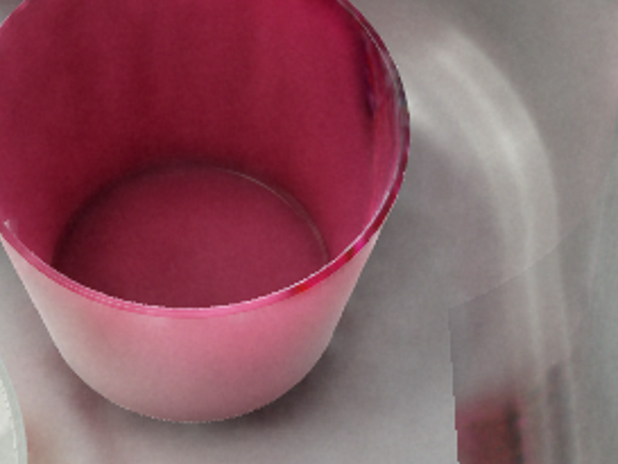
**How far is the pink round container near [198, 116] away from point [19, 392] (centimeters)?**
Approx. 7.9 centimetres.

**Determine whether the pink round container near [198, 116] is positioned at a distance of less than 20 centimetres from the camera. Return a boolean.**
False

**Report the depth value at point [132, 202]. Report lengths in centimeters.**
Approx. 41.9 centimetres.

